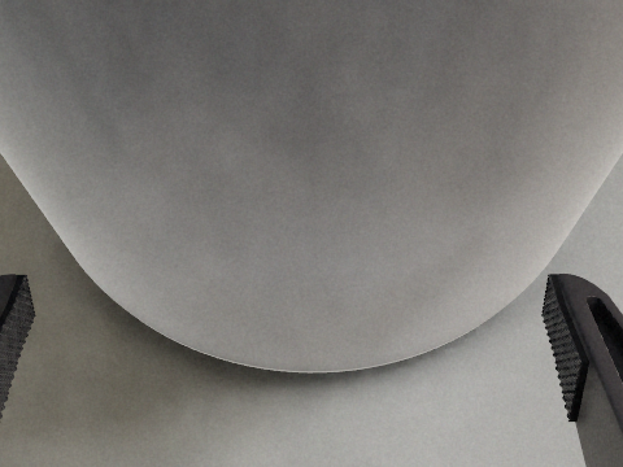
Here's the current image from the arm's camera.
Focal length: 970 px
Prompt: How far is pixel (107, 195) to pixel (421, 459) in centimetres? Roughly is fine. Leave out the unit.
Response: 13

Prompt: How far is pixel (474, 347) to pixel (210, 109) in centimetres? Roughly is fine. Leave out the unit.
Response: 17

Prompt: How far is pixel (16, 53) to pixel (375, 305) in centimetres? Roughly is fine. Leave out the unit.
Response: 11

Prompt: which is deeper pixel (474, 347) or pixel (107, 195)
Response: pixel (474, 347)

